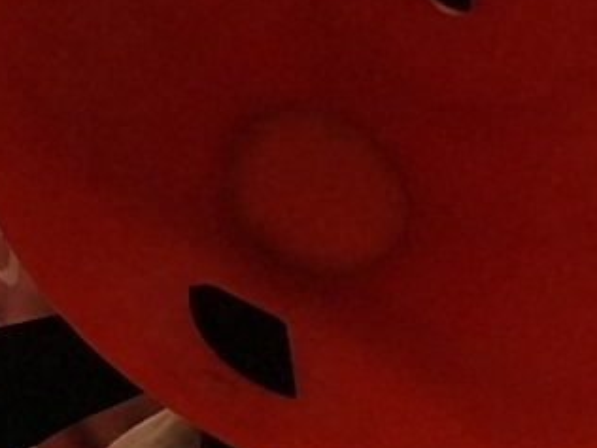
**Estimate the distance from the camera to the spot at (465,91). Measure in centimeters. No need to be exact.**
about 7 centimetres

**What's the distance to the spot at (582,180) from the camera position, in centimeters? No need to be exact.**
about 5 centimetres

**Need depth of the spot at (189,148) from the camera. Measure in centimeters. No need to be exact.**
about 8 centimetres

**How far is the spot at (189,148) away from the spot at (465,91), in centimeters? No need to be exact.**
about 5 centimetres

